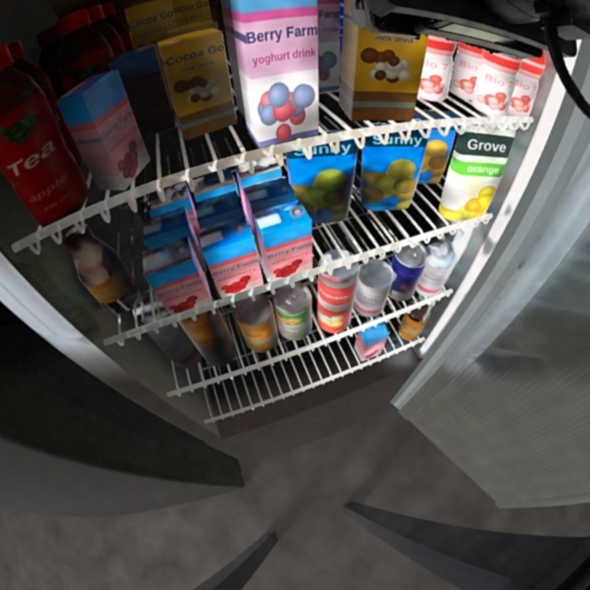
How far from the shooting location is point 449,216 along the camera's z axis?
0.374 meters

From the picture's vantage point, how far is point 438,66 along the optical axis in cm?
23.5

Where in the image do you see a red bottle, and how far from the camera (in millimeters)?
(39, 182), 156 millimeters

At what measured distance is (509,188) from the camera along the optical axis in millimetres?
346

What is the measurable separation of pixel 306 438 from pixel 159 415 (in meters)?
0.707

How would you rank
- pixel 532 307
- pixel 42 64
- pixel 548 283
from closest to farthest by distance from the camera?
pixel 42 64 → pixel 548 283 → pixel 532 307

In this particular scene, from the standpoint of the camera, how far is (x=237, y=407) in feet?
2.379

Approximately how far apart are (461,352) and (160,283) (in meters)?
0.574

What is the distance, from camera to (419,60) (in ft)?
0.515

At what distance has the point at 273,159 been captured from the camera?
13.53 inches

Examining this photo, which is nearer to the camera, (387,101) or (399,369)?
(387,101)

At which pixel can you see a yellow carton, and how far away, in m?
(199, 74), 0.196 m

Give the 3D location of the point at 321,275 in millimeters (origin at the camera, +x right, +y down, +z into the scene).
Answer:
(32, -24, 394)

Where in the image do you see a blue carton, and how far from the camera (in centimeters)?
(275, 235), 28.3 centimeters

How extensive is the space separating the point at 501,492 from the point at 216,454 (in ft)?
3.016

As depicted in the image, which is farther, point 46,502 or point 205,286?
point 46,502

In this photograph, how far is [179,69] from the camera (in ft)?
0.609

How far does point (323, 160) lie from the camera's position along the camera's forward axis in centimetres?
31.6

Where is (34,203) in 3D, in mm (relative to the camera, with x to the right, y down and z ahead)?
(-175, -61, 163)

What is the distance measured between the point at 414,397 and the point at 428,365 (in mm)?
190
